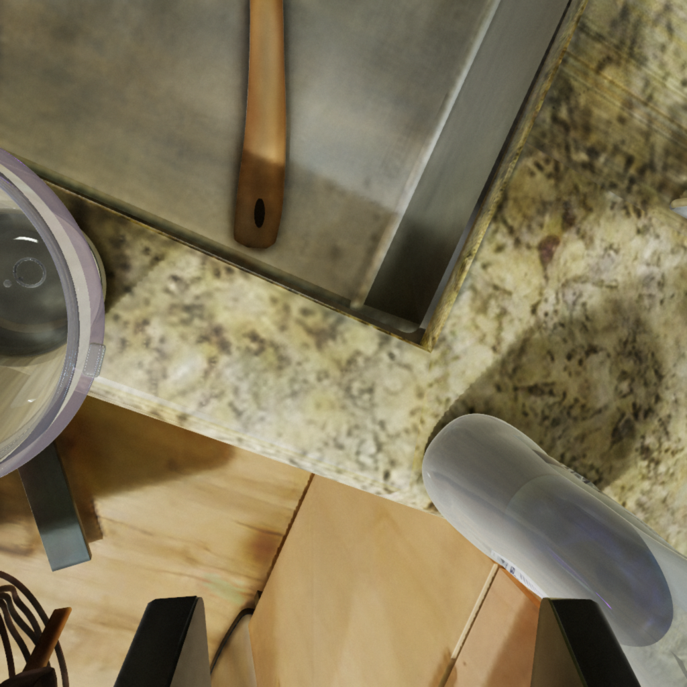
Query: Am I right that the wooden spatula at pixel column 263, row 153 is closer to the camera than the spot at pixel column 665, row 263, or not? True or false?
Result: False.
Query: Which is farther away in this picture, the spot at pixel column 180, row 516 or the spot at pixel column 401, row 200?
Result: spot at pixel column 180, row 516
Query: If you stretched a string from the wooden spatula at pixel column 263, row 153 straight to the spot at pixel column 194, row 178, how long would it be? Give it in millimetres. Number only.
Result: 55
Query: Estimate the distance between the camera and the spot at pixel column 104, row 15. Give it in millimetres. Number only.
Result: 420
